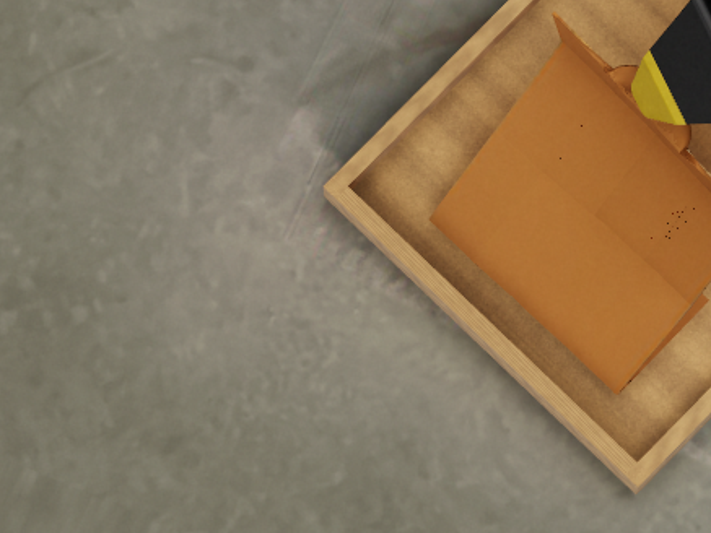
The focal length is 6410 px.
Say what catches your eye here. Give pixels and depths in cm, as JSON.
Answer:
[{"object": "wooden tray", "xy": [689, 428], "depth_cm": 291.6}, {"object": "brown sheet", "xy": [555, 174], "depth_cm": 291.0}]

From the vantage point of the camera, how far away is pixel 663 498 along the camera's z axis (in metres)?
2.936

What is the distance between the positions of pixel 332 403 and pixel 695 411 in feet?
0.550

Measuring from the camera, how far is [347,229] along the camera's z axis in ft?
9.712

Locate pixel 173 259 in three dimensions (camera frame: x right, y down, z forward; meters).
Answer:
(-0.084, -0.003, 2.959)

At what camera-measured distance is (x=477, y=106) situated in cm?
296.1

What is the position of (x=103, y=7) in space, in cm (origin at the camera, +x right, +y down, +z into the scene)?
(-11.7, -12.1, 298.1)

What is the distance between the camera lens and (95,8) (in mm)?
2980

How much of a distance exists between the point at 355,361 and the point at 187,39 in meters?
0.170

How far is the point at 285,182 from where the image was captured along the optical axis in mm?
2965

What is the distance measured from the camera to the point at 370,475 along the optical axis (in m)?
2.940

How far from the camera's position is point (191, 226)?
9.717 ft

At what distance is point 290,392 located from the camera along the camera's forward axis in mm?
2947
